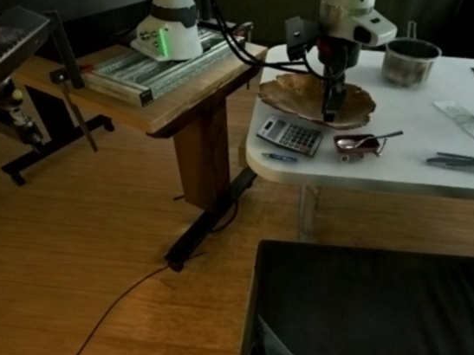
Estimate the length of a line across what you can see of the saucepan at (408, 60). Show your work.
Real span: about 19.5 cm
Edges: (386, 81), (427, 42)
Span in the image = sqrt((427 - 386)^2 + (81 - 42)^2) = 57 px
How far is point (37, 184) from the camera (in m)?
1.59
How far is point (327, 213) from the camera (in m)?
1.56
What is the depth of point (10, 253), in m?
1.30
